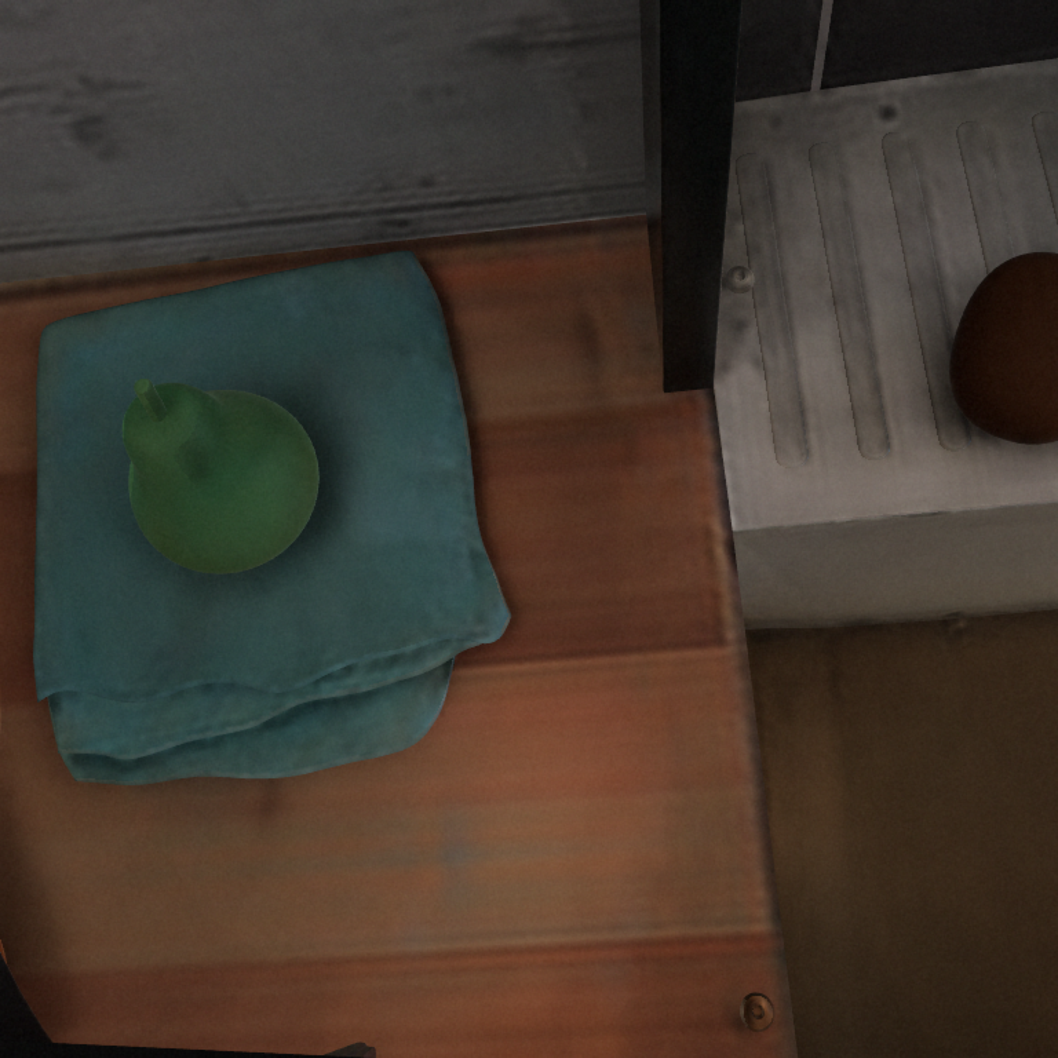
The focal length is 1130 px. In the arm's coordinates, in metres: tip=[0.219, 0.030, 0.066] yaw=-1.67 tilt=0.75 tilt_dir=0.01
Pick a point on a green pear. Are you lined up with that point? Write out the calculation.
Green pear: at (193, 464)
Going straight down, the gripper lands at: (594, 1026)
Error right in the image ≈ -0.077 m
Error up in the image ≈ 0.101 m
Image right, in the arm's axes = (cos(yaw), sin(yaw)) = (cos(-1.67), sin(-1.67)) = (-0.099, -0.995)
Image up, in the arm's axes = (-sin(yaw), cos(yaw)) = (0.995, -0.099)
Move = error right * image right + error up * image up = -0.077 * (-0.099, -0.995) + 0.101 * (0.995, -0.099) = (0.108, 0.067) m
Goal = tip + move = (0.219, 0.030) + (0.108, 0.067) = (0.327, 0.097) m
Distance to move = sqrt(0.108^2 + 0.067^2) = 0.127 m
Lined up (within 0.02 m)? 0.127 >= 0.02, so no
